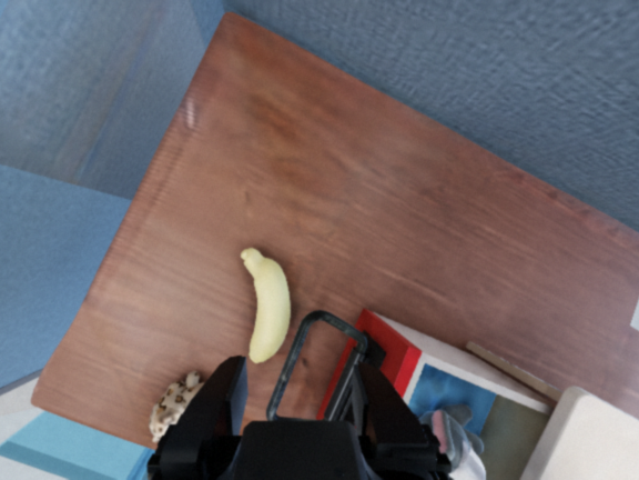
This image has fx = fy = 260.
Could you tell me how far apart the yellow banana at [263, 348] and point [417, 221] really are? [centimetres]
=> 18.6
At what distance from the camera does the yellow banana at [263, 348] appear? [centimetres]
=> 21.0
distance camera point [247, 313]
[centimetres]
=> 23.5
